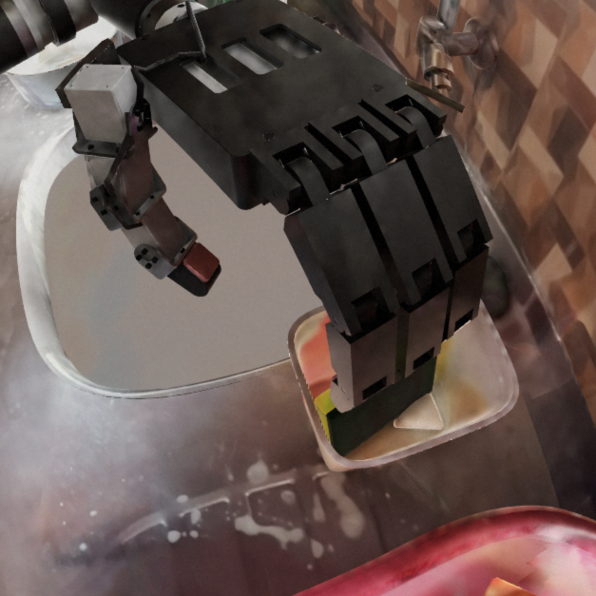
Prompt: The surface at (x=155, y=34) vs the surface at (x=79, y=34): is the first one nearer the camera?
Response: Yes

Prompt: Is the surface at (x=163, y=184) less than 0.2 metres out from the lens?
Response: No

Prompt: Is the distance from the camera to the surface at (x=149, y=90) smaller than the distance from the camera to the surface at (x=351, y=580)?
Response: No

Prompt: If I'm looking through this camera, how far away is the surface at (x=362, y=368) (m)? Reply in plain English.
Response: The surface at (x=362, y=368) sits 0.254 metres from the camera.

